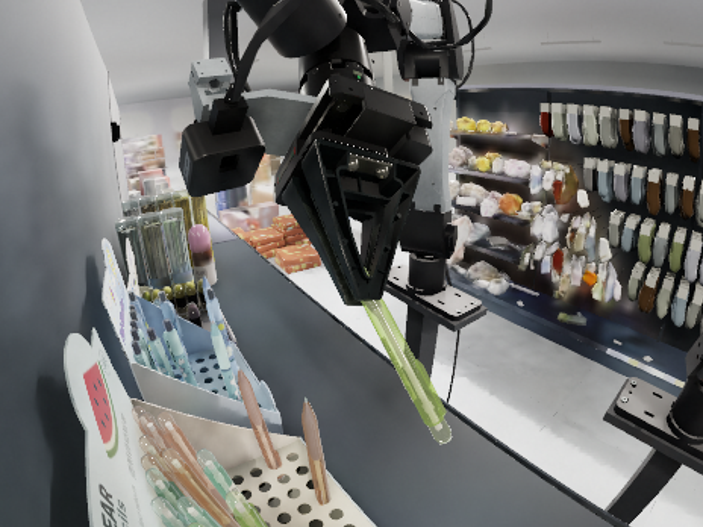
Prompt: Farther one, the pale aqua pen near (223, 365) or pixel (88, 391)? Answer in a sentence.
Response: I think the pale aqua pen near (223, 365).

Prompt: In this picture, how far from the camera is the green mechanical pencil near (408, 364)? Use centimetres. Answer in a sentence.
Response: It's 17.5 cm away.

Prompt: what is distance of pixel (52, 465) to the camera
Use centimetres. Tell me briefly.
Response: Roughly 9.2 cm.

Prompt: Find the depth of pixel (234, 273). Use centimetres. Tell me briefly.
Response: 75.2 cm or so.

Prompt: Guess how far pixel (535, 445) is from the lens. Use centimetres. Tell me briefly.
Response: About 153.6 cm.

